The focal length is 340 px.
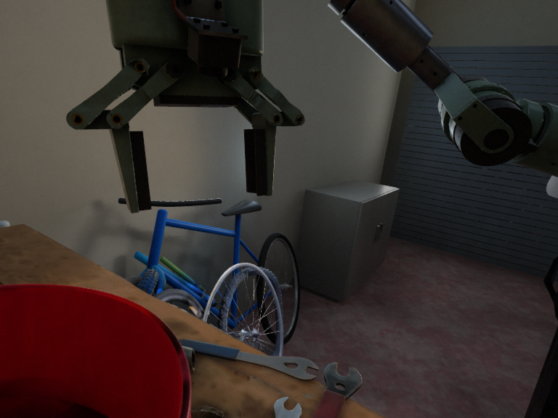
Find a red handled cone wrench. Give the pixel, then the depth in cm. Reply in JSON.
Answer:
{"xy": [330, 399], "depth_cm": 38.3}

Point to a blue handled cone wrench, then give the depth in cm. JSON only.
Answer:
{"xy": [298, 372], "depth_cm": 42.4}

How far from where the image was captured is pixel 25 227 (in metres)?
0.780

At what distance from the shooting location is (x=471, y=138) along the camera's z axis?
1.470 ft

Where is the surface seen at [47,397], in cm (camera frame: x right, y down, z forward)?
(-15.0, 12.3, 21.9)

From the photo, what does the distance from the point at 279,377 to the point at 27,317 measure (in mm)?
296

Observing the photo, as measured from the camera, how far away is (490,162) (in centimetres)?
46.4

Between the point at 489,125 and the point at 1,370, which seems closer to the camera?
the point at 1,370

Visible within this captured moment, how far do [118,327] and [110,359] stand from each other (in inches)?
0.94

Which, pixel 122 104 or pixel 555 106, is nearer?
pixel 122 104

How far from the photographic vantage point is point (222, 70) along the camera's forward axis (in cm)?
19.1

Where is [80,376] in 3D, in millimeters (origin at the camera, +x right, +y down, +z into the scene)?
(-128, 108, 217)

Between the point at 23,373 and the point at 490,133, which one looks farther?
the point at 490,133

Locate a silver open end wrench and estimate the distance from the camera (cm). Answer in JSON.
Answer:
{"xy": [280, 409], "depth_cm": 36.1}

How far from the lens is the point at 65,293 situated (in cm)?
20.8

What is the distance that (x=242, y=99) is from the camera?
0.843 feet

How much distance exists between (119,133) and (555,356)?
1.015 m

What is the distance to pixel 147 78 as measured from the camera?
7.88 inches

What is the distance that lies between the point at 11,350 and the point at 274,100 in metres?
0.233

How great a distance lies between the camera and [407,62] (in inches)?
19.78
